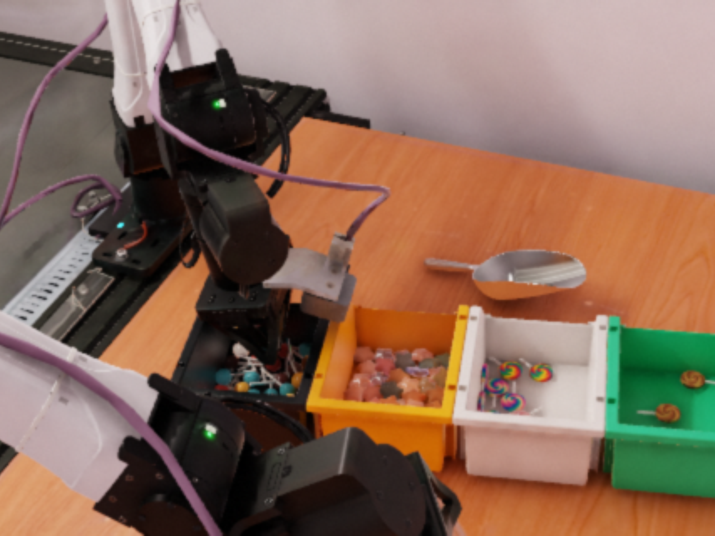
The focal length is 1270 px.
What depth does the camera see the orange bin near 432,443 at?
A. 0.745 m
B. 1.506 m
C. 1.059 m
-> C
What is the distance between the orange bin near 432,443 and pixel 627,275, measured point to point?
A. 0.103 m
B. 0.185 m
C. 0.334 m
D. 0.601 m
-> C
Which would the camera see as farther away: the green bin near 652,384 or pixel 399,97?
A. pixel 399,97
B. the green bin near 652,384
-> A
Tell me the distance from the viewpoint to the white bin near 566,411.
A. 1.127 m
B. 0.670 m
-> A
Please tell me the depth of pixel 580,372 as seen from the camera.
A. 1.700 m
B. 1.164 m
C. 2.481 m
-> B
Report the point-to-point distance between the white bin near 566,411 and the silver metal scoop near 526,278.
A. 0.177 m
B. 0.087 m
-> A
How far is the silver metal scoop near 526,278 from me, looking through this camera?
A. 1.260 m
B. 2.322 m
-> A
